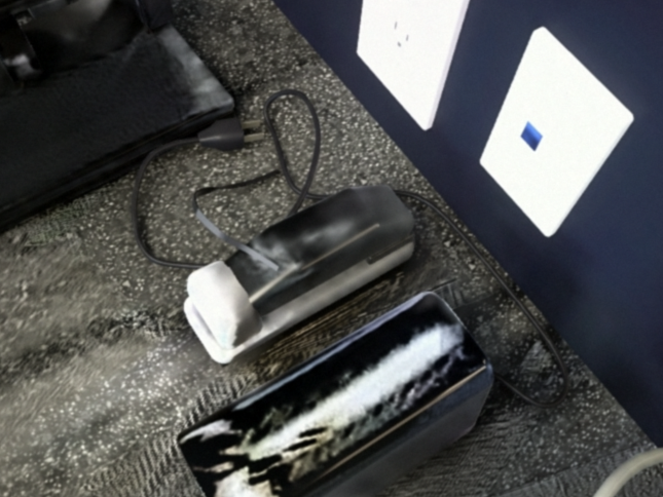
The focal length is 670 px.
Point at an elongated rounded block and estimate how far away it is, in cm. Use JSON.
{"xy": [226, 325], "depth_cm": 40.2}
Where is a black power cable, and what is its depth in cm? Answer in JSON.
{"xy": [228, 137], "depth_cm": 50.5}
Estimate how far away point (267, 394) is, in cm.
34.8
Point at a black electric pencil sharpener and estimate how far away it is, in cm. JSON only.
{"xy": [290, 438], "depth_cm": 33.8}
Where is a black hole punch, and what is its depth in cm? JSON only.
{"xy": [13, 90], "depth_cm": 49.9}
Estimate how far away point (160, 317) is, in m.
0.462
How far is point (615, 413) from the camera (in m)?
0.471
